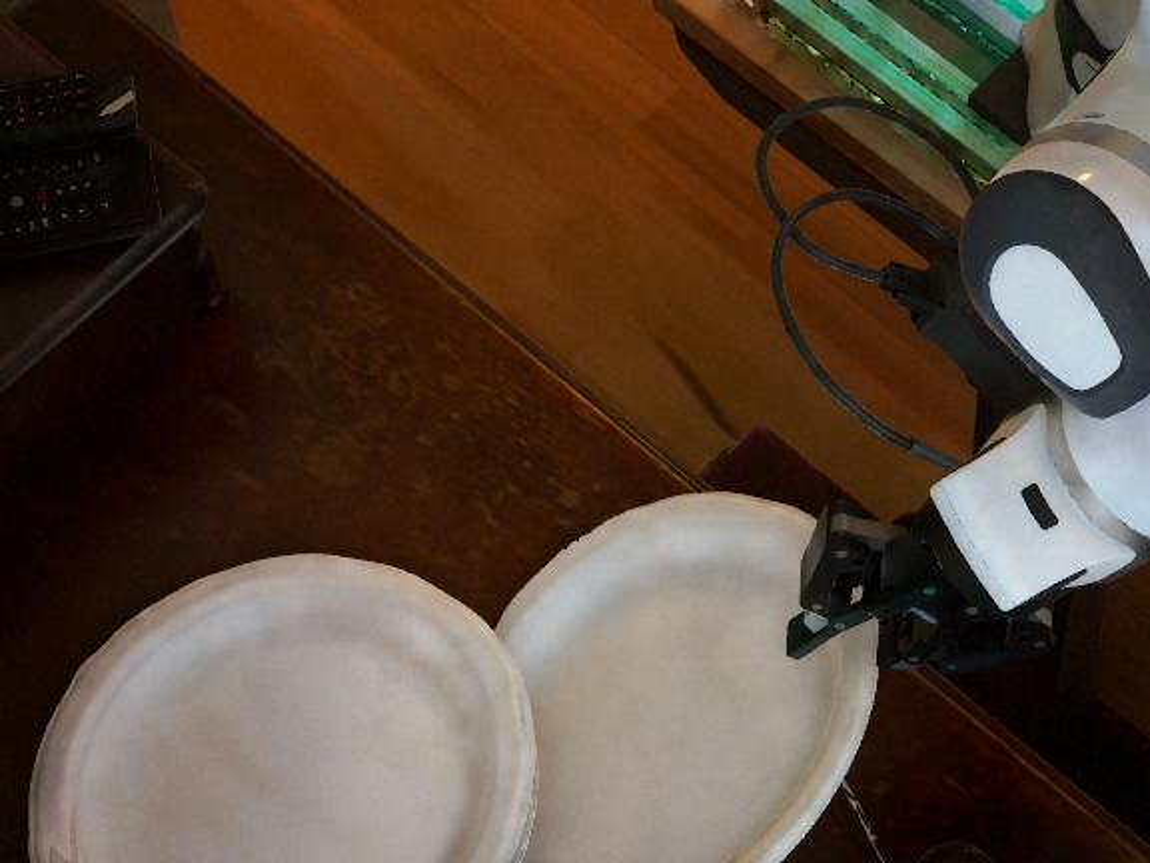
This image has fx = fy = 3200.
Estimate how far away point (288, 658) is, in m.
1.663
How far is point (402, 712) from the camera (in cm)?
163.9
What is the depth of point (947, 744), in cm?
166.6
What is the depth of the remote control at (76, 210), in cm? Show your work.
Physical span ≈ 5.2 cm
Edge pixels: (65, 152), (83, 247)
Apparent span = √((83 − 65)² + (247 − 152)²) = 97 px
Distance from the camera = focal length × physical span / apparent span = 3200 × 5.2 / 97 = 171.5 cm
